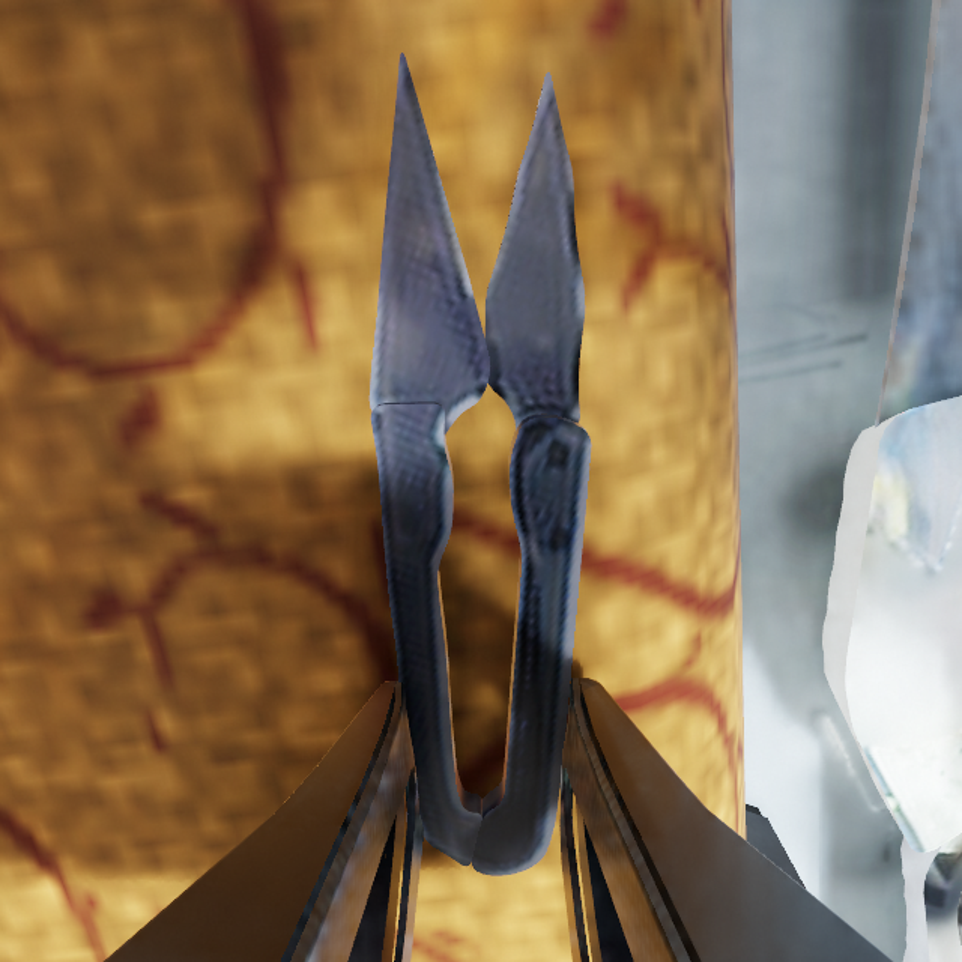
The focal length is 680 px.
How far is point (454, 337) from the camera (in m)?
0.086
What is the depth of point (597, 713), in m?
0.088
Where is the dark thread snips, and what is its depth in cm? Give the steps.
Location: (433, 347)
Edge pixels: (377, 468), (590, 457)
Size in pixels = sqrt((590 - 377)^2 + (468 - 457)^2) = 213 px
Physical size ≈ 2.8 cm
Depth = focal length * physical size / size in pixels = 680 * 2.8 / 213 = 8.9 cm
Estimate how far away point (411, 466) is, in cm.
8.9
